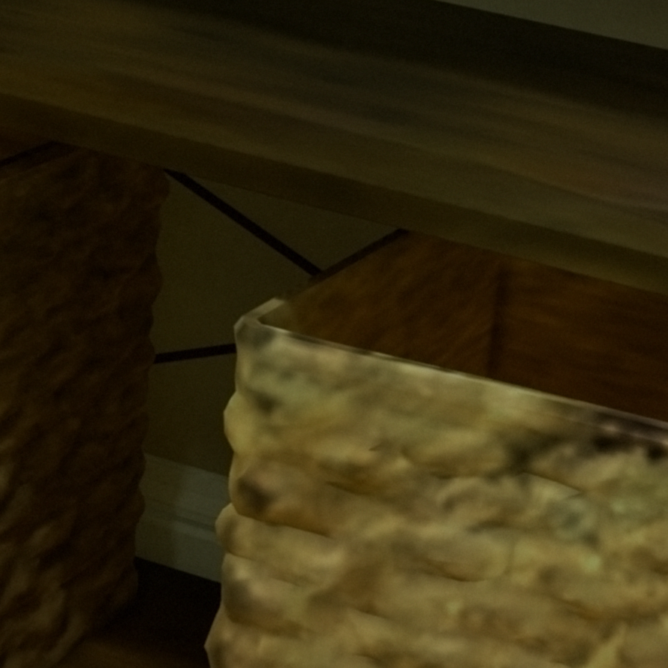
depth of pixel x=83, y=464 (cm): 115.5
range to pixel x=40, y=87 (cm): 88.4
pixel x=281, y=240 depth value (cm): 124.6
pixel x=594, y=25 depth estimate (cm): 113.0
